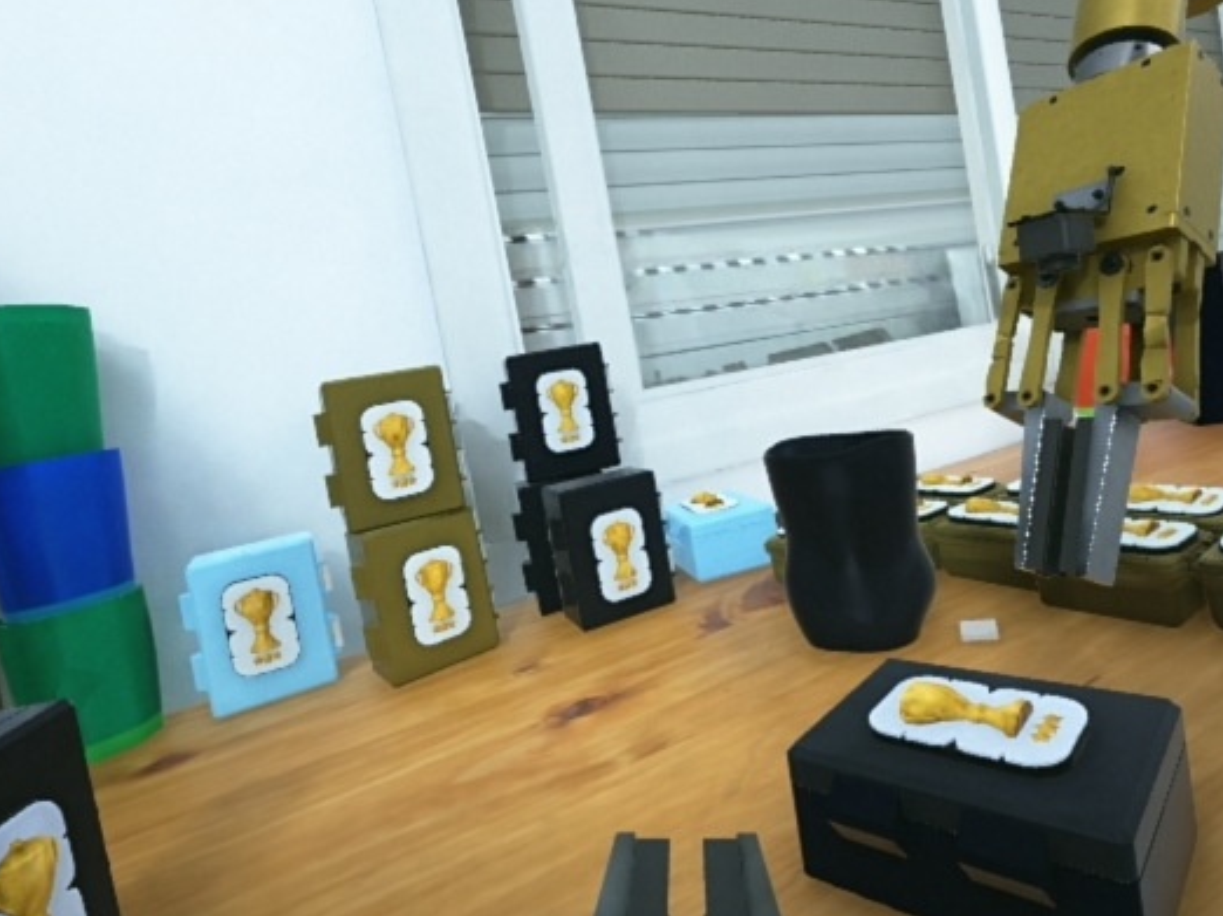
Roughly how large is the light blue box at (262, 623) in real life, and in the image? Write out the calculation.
Physical size: about 12.4 cm
Endpoints: (244, 545), (279, 697)
Size in the image = sqrt((279 - 244)^2 + (697 - 545)^2) = 156 px
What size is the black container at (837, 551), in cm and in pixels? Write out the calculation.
Physical size: about 16.2 cm
Endpoints: (836, 433), (871, 653)
Size in the image = sqrt((871 - 836)^2 + (653 - 433)^2) = 223 px
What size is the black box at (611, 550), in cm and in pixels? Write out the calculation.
Physical size: about 12.7 cm
Endpoints: (597, 473), (624, 618)
Size in the image = sqrt((624 - 597)^2 + (618 - 473)^2) = 147 px
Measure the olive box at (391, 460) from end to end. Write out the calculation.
Physical size: about 11.9 cm
Endpoints: (376, 373), (403, 522)
Size in the image = sqrt((403 - 376)^2 + (522 - 373)^2) = 151 px
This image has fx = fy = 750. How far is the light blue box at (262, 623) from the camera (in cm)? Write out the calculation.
Distance = focal length * physical size / size in the image = 750 * 12.4 / 156 = 59.6 cm
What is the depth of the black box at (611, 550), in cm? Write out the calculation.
Distance = focal length * physical size / size in the image = 750 * 12.7 / 147 = 64.8 cm
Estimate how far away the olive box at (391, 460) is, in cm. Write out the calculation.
Distance = focal length * physical size / size in the image = 750 * 11.9 / 151 = 59.1 cm
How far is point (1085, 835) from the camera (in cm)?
22.0
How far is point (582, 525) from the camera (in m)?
0.619
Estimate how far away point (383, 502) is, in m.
0.582
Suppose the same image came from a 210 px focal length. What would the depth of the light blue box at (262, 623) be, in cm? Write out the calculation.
Distance = focal length * physical size / size in the image = 210 * 12.4 / 156 = 16.7 cm
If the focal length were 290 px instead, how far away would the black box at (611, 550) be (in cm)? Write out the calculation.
Distance = focal length * physical size / size in the image = 290 * 12.7 / 147 = 25.1 cm
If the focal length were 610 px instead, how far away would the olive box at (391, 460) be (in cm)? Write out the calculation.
Distance = focal length * physical size / size in the image = 610 * 11.9 / 151 = 48.1 cm
